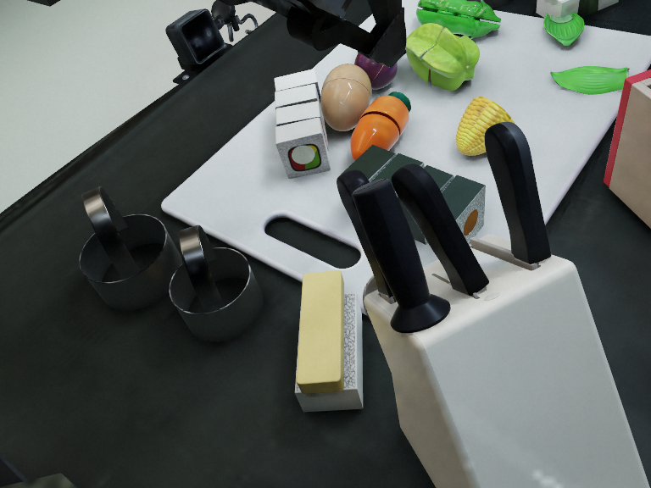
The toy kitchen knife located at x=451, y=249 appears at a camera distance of 8.9 in.
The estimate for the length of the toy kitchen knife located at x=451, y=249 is 2.2 in.
